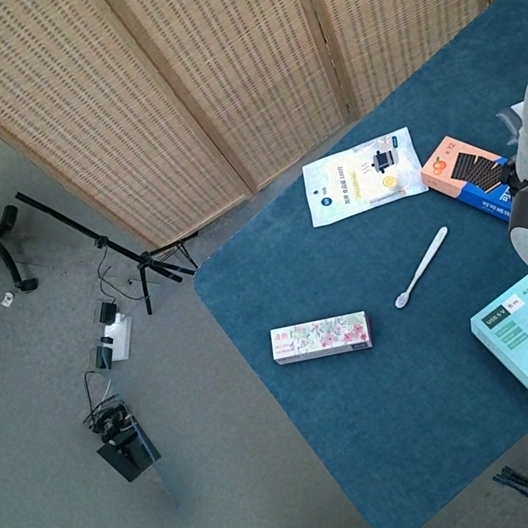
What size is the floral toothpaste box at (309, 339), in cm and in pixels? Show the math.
Actual size: about 20.1 cm
Opposite edges: (272, 347), (369, 328)
Size in pixels = sqrt((369 - 272)^2 + (347 - 328)^2) = 99 px
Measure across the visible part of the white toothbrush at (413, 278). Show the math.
Actual size: about 19.5 cm
Opposite edges: (397, 307), (445, 227)
Size in pixels = sqrt((445 - 397)^2 + (307 - 227)^2) = 93 px
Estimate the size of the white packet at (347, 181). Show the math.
Actual size: about 25.8 cm
Opposite edges: (306, 196), (417, 158)
Size in pixels = sqrt((417 - 306)^2 + (196 - 158)^2) = 117 px
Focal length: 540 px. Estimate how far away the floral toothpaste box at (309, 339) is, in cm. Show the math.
Distance = focal length * actual size / size in pixels = 540 * 20.1 / 99 = 109.6 cm
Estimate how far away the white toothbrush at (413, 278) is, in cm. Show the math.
Distance = focal length * actual size / size in pixels = 540 * 19.5 / 93 = 113.2 cm
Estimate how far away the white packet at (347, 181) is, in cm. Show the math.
Distance = focal length * actual size / size in pixels = 540 * 25.8 / 117 = 119.1 cm
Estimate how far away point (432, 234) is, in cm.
112.1
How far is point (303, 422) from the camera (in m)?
1.068
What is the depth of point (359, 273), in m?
1.145
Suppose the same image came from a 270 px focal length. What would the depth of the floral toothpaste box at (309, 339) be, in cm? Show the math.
Distance = focal length * actual size / size in pixels = 270 * 20.1 / 99 = 54.8 cm
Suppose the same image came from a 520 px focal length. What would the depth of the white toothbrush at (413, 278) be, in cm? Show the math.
Distance = focal length * actual size / size in pixels = 520 * 19.5 / 93 = 109.0 cm
